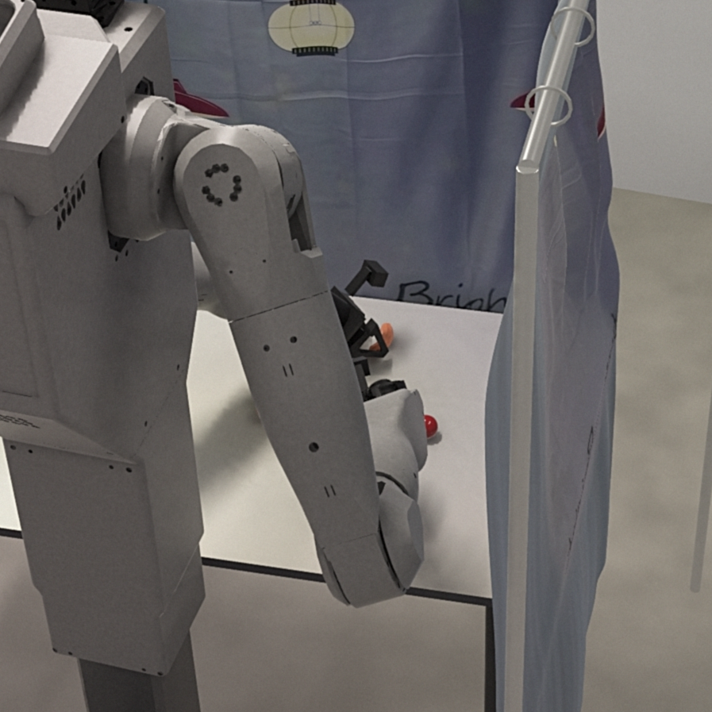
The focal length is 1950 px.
camera range to the point at (100, 84) (metres) = 1.88
3D distance between the point at (20, 297) and the point at (368, 436) (metres) = 0.40
estimated depth of the point at (20, 297) (metres) = 1.93
depth to the point at (36, 548) (metres) = 2.45
point-to-point distance the point at (139, 341)–the point at (36, 456) (metres) = 0.23
direct distance the point at (100, 84)–the point at (36, 548) (metres) = 0.78
